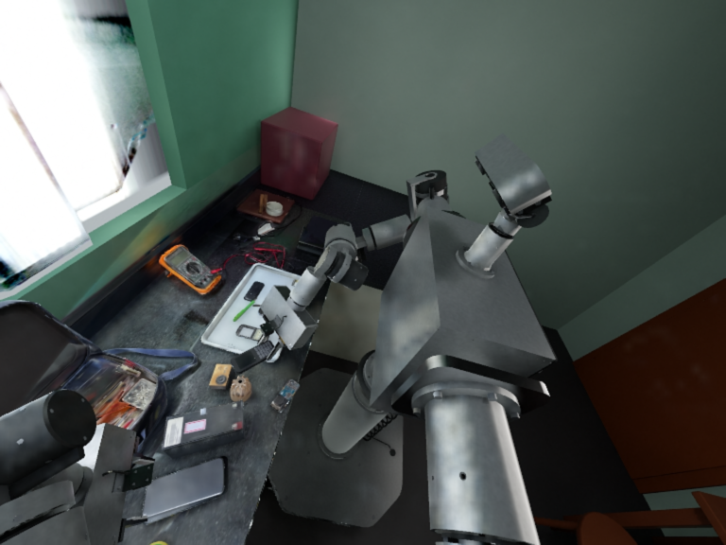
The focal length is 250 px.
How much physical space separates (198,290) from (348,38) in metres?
1.56

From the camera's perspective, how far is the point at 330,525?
1.22 metres

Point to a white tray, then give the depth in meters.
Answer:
(263,273), 1.032 meters

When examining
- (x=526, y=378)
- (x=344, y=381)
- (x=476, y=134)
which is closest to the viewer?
(x=526, y=378)

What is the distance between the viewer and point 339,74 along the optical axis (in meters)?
1.53

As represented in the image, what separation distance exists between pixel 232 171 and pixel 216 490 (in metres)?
1.20

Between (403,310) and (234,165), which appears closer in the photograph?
(403,310)

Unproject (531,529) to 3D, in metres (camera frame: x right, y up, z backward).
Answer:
(0.156, -0.238, -0.234)

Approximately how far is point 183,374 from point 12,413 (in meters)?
0.52

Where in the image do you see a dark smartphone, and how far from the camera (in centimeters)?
(176, 491), 53.8 centimeters

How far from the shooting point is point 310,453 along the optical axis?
1.08m

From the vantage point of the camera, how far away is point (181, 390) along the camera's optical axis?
0.68 meters

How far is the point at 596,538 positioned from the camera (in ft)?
3.53

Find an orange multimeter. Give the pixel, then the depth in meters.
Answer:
[181,259], 0.854 meters

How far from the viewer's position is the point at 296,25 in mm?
1403

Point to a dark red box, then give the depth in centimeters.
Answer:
(286,161), 138.8 centimeters

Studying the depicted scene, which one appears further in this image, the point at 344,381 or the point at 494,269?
the point at 344,381

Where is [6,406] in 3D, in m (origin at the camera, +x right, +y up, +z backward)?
(-0.685, -0.257, -0.485)

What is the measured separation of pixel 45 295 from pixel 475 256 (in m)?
0.93

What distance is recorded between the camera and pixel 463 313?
1.100 feet

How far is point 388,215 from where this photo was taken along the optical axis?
65.84 inches

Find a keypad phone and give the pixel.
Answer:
(264, 349)
